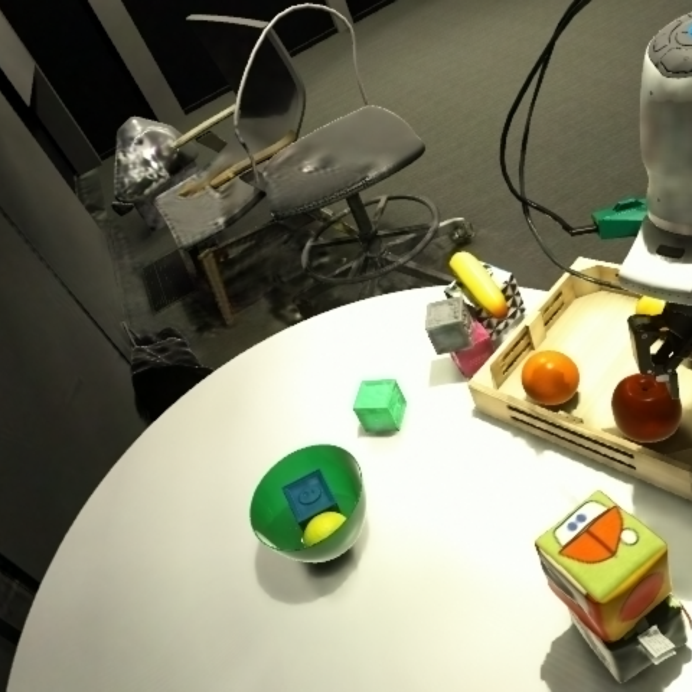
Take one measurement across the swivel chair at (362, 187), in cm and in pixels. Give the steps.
Actual size ≈ 56.1 cm
Endpoints: (345, 115), (384, 275)
Size in pixels = √((384 − 345)² + (275 − 115)²) = 165 px
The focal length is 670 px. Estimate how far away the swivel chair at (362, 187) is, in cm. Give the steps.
Depth = focal length × actual size / size in pixels = 670 × 56.1 / 165 = 227.8 cm
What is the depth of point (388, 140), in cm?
200.1
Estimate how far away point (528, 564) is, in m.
0.735
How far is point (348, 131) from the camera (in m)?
2.143
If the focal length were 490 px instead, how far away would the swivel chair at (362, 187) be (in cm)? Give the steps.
Depth = focal length × actual size / size in pixels = 490 × 56.1 / 165 = 166.6 cm
